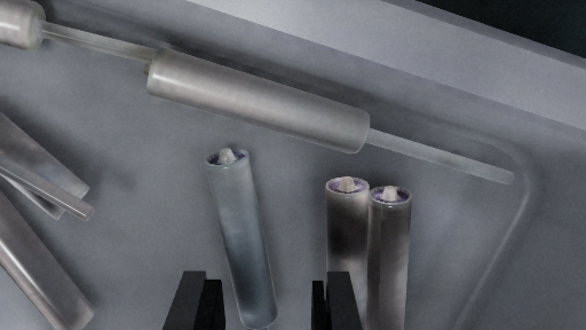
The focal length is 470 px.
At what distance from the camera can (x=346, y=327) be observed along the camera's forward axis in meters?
0.075

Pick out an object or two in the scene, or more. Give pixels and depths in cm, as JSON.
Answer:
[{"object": "metallic cylinder", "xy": [253, 314], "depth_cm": 12.1}, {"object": "grey cylinder", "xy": [165, 84], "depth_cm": 9.4}]

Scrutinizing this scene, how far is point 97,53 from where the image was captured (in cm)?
10.6

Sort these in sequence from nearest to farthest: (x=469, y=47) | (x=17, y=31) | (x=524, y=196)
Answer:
(x=469, y=47)
(x=17, y=31)
(x=524, y=196)

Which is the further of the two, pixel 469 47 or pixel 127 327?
pixel 127 327

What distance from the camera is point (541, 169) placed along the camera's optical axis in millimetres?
112

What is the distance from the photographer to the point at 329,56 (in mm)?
63

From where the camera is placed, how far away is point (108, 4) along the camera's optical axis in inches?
3.31

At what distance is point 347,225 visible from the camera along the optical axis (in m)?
0.111

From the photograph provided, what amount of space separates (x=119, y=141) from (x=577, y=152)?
10.1 cm

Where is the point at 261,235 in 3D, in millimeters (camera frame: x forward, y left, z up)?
(116, 8, -18)

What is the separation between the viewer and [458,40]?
0.060 m

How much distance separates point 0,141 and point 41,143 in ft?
0.040

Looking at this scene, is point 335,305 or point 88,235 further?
point 88,235

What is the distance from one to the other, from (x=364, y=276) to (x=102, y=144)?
7.3 centimetres

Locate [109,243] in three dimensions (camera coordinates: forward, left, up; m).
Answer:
(0.125, 0.049, -0.021)

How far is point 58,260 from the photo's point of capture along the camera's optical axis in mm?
127

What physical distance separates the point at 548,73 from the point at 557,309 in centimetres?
7.0
